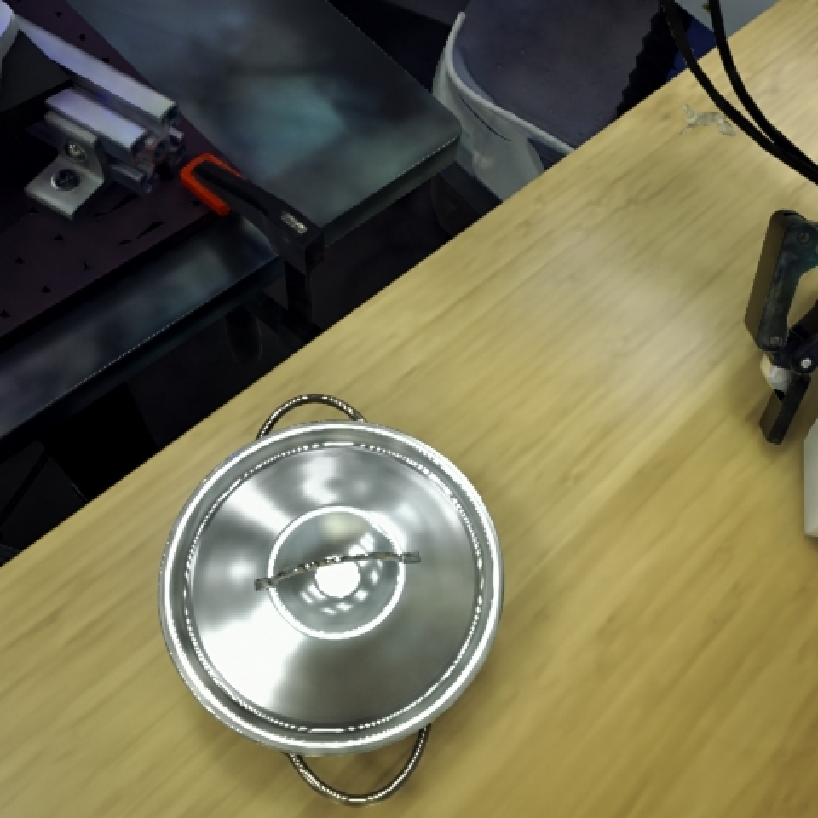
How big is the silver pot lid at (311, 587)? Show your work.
Real size ≈ 12.0 cm
Endpoints: (158, 587), (504, 587)
Apparent size = 504 - 158 = 346 px
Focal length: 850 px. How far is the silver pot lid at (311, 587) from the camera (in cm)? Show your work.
Distance = focal length × real size / apparent size = 850 × 12.0 / 346 = 29.5 cm
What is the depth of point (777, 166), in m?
0.51
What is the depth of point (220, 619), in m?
0.29
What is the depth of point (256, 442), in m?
0.32
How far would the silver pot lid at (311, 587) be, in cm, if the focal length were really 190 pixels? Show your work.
Distance = focal length × real size / apparent size = 190 × 12.0 / 346 = 6.6 cm
